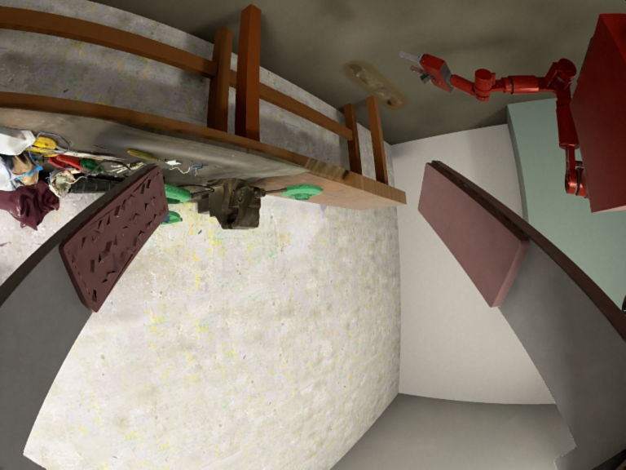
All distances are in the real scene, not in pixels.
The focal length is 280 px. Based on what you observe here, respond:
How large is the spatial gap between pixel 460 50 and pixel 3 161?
187.6 cm

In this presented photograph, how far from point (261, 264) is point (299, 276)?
0.29m

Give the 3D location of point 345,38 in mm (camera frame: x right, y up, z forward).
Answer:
(158, 964, 1150)

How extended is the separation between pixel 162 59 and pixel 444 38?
4.288 feet

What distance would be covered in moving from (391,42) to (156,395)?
188.8 cm

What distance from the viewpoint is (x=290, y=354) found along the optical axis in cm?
142.3

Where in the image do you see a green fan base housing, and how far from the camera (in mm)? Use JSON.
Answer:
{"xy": [171, 194], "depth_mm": 735}

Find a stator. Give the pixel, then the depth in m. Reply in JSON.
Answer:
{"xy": [59, 177], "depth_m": 0.542}

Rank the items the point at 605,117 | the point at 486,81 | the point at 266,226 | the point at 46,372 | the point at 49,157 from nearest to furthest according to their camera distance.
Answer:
1. the point at 46,372
2. the point at 605,117
3. the point at 49,157
4. the point at 486,81
5. the point at 266,226

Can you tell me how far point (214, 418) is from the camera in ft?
3.28

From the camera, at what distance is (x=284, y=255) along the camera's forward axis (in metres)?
1.44

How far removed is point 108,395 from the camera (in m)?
0.67

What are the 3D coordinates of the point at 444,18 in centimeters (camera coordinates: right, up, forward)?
(60.9, 100.1, 93.3)

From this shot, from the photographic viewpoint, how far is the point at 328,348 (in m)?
1.71

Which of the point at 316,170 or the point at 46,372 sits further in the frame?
the point at 316,170

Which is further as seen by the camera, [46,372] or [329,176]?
[329,176]

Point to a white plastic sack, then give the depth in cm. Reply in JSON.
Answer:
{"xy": [19, 139], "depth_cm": 30.3}

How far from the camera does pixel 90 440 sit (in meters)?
0.57

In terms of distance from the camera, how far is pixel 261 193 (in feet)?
2.89

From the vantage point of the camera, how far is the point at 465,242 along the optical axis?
0.228ft

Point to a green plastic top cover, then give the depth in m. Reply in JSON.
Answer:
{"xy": [293, 192], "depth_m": 1.135}
